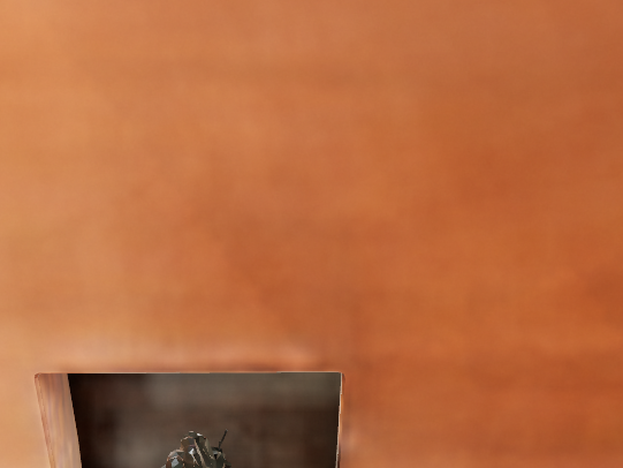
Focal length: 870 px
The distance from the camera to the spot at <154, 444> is 0.129 meters.
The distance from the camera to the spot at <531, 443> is 0.098 meters.
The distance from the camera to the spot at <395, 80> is 0.086 meters.
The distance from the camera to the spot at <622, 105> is 0.086 meters.
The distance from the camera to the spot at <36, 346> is 0.097 meters.
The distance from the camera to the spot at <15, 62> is 0.087 meters.
